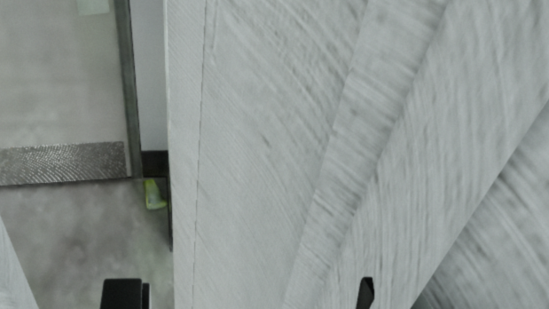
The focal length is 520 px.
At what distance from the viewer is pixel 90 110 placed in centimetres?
186.7

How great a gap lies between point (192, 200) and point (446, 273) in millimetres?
147

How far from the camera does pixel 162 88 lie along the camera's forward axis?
6.146 feet

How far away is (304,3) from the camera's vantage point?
0.104 meters

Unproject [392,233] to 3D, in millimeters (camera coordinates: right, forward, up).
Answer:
(15, 73, -10)

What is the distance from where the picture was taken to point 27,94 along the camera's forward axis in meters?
1.755

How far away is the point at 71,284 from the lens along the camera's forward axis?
1.773m

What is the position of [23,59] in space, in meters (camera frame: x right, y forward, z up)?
(-0.858, 1.656, 0.327)

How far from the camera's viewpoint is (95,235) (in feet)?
6.341

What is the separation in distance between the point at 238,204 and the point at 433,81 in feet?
0.364

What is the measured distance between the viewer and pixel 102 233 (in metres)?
1.943

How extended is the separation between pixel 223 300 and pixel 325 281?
0.377 feet

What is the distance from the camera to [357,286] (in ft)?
0.291

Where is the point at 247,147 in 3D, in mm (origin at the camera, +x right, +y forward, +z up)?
(-8, 149, 2)

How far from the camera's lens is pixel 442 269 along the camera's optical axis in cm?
8.2
